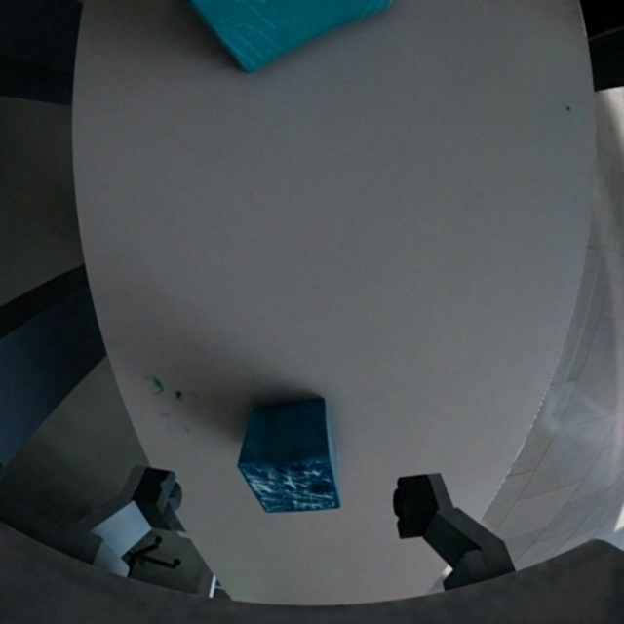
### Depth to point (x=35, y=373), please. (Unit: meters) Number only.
0.330

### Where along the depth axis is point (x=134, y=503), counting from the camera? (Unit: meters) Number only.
0.081

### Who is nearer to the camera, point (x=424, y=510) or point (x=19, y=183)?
point (x=424, y=510)

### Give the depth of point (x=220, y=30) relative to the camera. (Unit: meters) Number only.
0.086

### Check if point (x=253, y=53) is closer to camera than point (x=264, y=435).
Yes

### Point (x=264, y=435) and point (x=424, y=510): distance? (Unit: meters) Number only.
0.128

